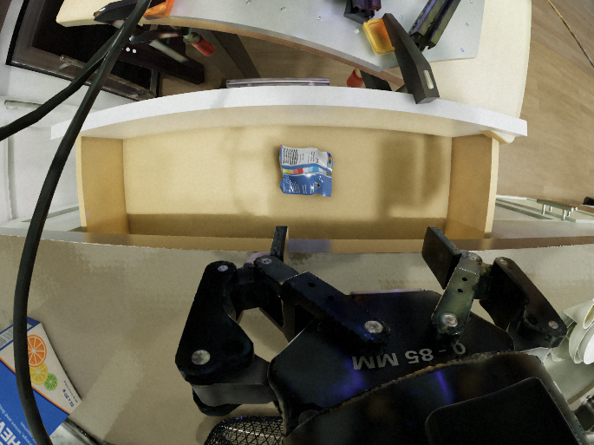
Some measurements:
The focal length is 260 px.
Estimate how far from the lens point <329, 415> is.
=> Around 3.9 cm.
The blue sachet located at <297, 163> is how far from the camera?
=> Its depth is about 35.0 cm.
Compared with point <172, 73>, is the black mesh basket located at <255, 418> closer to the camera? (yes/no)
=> yes
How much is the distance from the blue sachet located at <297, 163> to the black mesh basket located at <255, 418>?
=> Around 32.9 cm, point to point.
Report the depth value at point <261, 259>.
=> About 11.3 cm from the camera.
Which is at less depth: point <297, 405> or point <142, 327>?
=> Point <297, 405> is the nearer one.
